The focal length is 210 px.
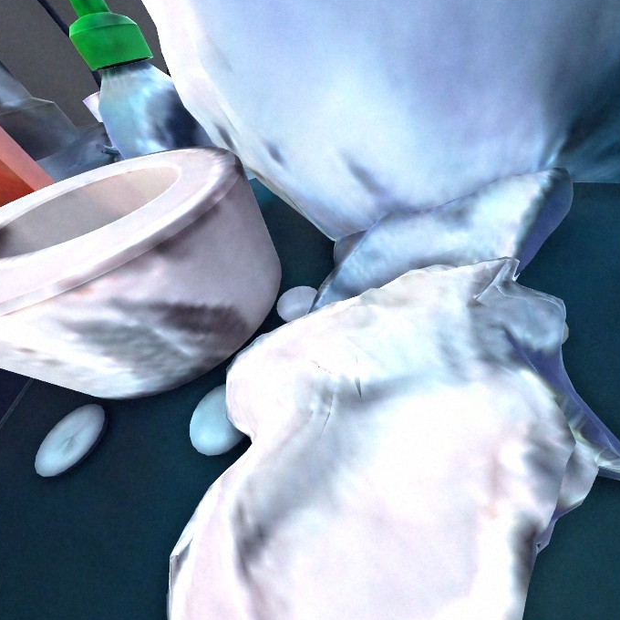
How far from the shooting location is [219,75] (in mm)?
65

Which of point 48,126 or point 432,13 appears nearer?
point 432,13

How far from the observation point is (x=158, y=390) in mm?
97

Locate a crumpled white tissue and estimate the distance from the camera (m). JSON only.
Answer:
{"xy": [386, 423], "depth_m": 0.050}

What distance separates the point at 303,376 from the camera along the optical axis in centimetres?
6.2

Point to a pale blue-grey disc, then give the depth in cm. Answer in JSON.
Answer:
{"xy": [87, 432], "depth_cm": 9.5}

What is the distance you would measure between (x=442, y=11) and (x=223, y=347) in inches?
4.49

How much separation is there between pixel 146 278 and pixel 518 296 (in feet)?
0.367

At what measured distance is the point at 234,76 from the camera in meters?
0.063

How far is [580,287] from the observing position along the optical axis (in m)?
0.089

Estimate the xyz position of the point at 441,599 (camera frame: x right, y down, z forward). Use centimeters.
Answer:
(2.4, 5.2, 3.8)

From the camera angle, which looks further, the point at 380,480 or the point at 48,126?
the point at 48,126

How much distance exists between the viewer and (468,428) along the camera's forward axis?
0.042 m

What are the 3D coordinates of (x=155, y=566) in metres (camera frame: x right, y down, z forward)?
(-0.045, 0.075, 0.066)

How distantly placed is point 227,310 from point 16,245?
0.306 ft

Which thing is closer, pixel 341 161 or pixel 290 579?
pixel 290 579

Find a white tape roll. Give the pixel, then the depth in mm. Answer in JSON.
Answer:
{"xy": [176, 230], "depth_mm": 65}

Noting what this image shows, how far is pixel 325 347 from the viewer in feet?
0.199

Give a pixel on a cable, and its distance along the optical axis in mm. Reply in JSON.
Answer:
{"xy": [63, 25], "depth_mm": 322}

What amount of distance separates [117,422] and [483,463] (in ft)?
0.431

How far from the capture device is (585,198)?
124 mm
